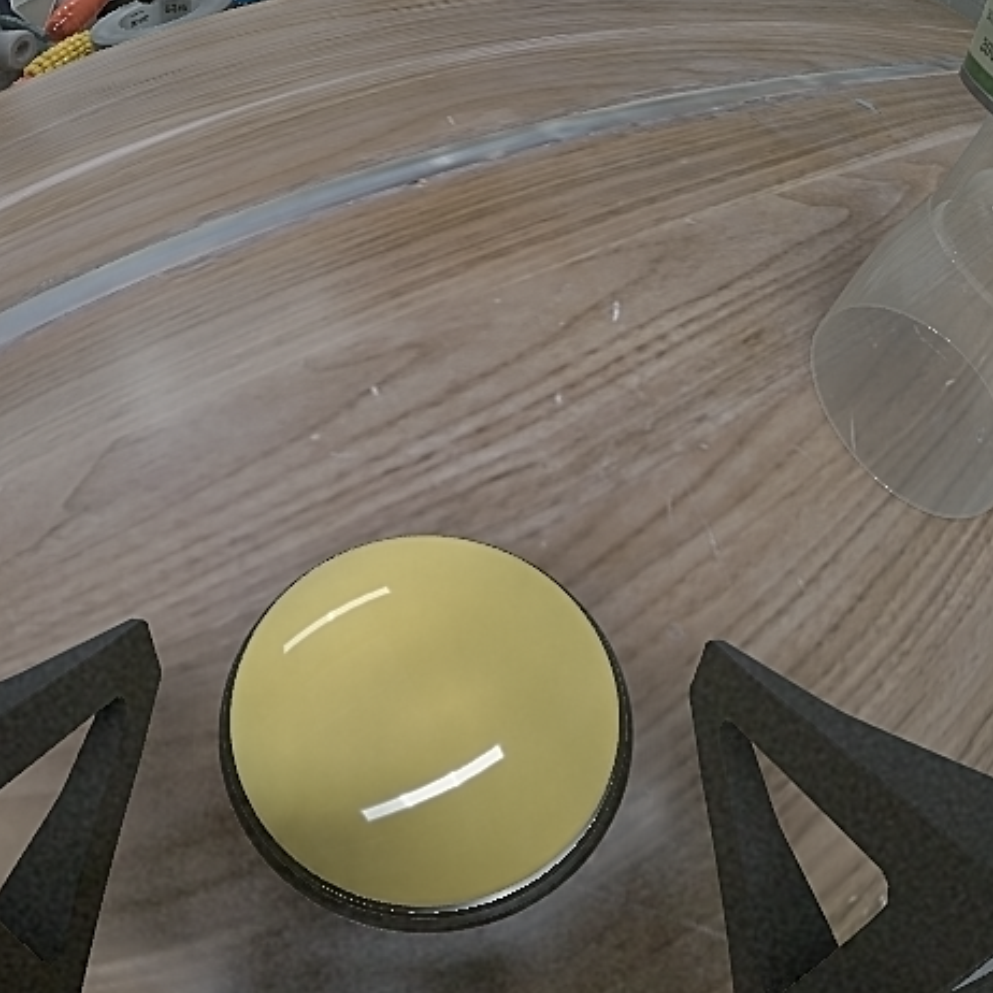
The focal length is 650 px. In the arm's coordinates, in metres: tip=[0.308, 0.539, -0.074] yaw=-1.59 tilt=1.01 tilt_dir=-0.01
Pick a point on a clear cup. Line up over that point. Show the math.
Clear cup: pixel (976, 308)
Spot straight below the gripper: (425, 688)
Error right in the picture ≈ 0.139 m
Error up in the picture ≈ 0.073 m
Picture right, in the arm's axes = (cos(yaw), sin(yaw)) = (cos(-1.59), sin(-1.59)) = (-0.019, -1.000)
Picture up, in the arm's axes = (-sin(yaw), cos(yaw)) = (1.000, -0.019)
Move = error right · picture right + error up · picture up = 0.139 · (-0.019, -1.000) + 0.073 · (1.000, -0.019) = (0.070, -0.140) m
Target = tip + move = (0.308, 0.539) + (0.070, -0.140) = (0.378, 0.399) m
Length of the move = √(0.070² + (-0.140)²) = 0.157 m
Lined up before the move (within 0.02 m)? 0.157 ≥ 0.02, so no
